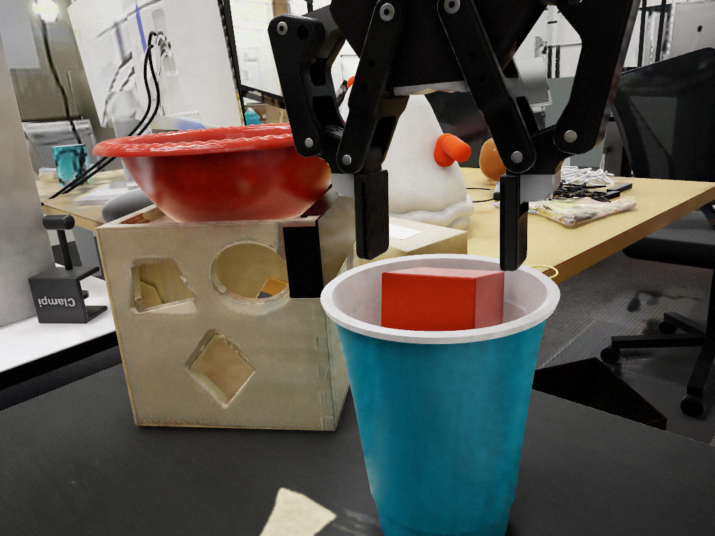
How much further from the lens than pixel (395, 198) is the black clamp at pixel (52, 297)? That's about 5.1 inches.
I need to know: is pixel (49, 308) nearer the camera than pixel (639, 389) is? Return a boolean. True
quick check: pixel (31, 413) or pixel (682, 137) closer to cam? Pixel (31, 413).
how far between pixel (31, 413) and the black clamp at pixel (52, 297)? I'd say 17.1 inches.
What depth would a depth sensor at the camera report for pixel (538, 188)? Close to 8.2 inches.
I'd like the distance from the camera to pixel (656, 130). The depth is 65.0 inches.
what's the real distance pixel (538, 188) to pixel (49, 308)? 30.7 inches
